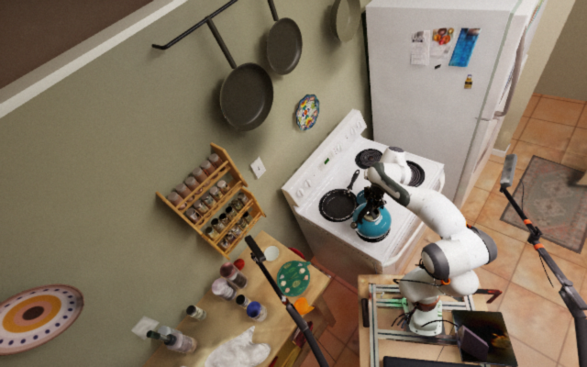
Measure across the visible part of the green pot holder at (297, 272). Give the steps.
Real size ~ 19.4 cm
Edge pixels: (292, 297), (294, 260)
Apparent size = sqrt((294 - 292)**2 + (297 - 260)**2) = 37 px
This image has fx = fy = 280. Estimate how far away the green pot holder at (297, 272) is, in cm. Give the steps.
Depth = focal length * real size / apparent size = 280 * 19.4 / 37 = 146.8 cm
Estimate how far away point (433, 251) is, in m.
0.841
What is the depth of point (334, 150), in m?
1.752
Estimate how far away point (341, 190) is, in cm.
178.1
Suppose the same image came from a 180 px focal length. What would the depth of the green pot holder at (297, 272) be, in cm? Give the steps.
Depth = focal length * real size / apparent size = 180 * 19.4 / 37 = 94.4 cm
